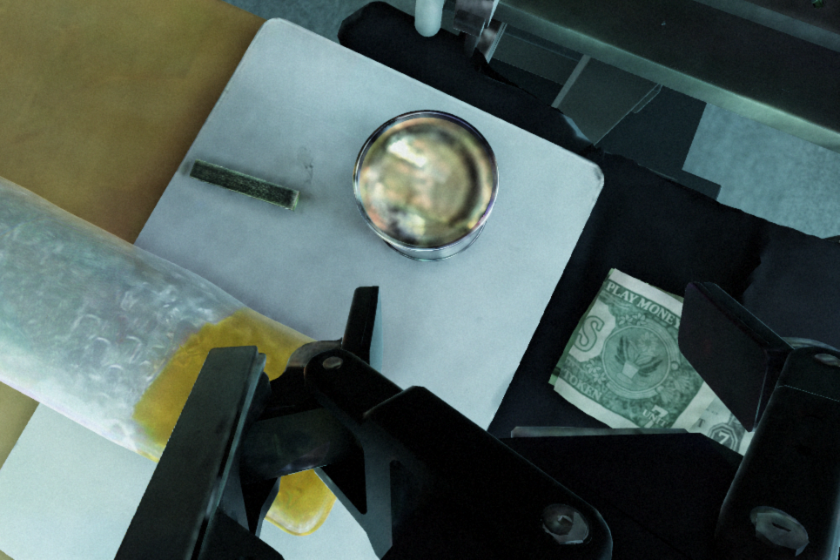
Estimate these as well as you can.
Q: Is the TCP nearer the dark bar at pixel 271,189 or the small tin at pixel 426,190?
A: The small tin.
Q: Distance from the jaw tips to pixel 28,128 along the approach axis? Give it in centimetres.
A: 15.1 centimetres.
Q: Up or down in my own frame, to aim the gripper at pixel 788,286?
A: Down.
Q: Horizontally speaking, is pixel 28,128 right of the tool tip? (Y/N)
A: N.
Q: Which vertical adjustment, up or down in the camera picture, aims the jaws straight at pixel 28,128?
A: Up.
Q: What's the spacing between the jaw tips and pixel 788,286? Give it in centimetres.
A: 17.5 centimetres.
